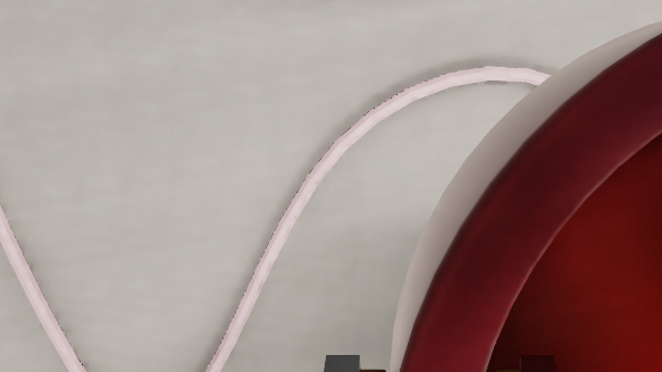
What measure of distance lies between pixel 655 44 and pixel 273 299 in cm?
15.2

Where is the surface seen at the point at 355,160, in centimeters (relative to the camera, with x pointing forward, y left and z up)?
(22.7, -0.6, 0.6)

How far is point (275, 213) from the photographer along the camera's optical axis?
229 millimetres

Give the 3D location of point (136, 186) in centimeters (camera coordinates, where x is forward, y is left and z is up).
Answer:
(22.5, 4.2, 0.0)

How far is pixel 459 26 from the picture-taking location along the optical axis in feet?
0.72

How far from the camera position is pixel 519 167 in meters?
0.10

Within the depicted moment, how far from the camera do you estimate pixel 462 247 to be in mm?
97

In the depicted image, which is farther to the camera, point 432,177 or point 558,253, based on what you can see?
point 432,177

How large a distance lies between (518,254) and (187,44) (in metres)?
0.14

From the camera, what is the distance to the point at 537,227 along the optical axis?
0.317 feet

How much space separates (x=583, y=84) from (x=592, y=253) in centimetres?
3.3

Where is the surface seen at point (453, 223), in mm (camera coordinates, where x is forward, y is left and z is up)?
(105, -13, -4)

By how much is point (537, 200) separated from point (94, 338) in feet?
0.53

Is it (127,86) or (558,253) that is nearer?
(558,253)

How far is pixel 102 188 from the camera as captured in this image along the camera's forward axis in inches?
8.86

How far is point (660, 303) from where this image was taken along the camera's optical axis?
0.424 feet

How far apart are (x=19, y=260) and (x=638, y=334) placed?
143mm

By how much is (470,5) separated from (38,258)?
11.0 centimetres

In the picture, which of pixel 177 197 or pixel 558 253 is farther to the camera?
pixel 177 197

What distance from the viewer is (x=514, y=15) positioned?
8.70 inches

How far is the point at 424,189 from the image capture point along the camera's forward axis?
230mm
